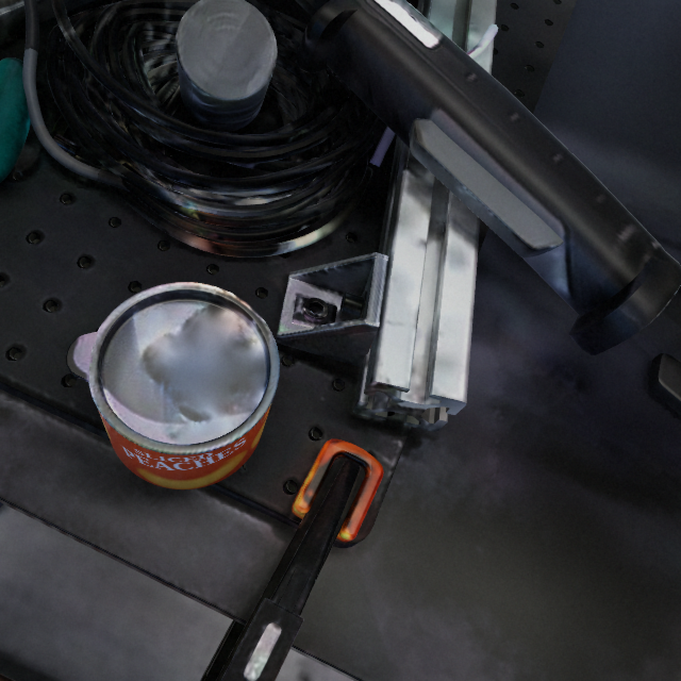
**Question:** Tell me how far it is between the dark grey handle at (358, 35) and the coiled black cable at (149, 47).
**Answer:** 12.0 centimetres

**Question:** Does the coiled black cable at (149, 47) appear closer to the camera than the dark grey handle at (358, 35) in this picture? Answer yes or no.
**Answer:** no

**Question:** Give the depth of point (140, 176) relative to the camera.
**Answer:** 29.5 centimetres

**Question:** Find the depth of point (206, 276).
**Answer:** 30.2 centimetres

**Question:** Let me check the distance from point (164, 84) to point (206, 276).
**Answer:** 11.9 centimetres

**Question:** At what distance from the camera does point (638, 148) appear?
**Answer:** 42.4 centimetres

